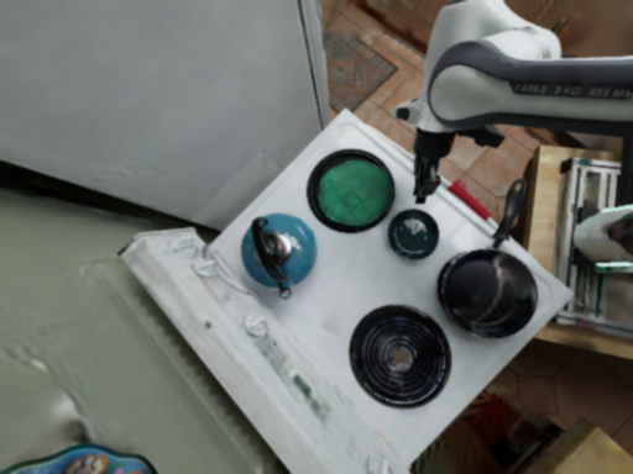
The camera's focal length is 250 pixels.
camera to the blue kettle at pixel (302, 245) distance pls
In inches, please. Roughly 23.1in.
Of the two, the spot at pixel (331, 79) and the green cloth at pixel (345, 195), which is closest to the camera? Looks like the green cloth at pixel (345, 195).
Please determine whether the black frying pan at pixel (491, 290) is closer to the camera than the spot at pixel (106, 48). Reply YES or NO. NO
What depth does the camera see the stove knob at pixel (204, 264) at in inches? Close to 20.1in.
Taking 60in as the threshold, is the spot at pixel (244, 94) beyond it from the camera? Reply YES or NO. NO
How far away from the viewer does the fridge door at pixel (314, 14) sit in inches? That's 27.2in.
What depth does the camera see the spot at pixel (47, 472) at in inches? Its depth is about 9.5in.
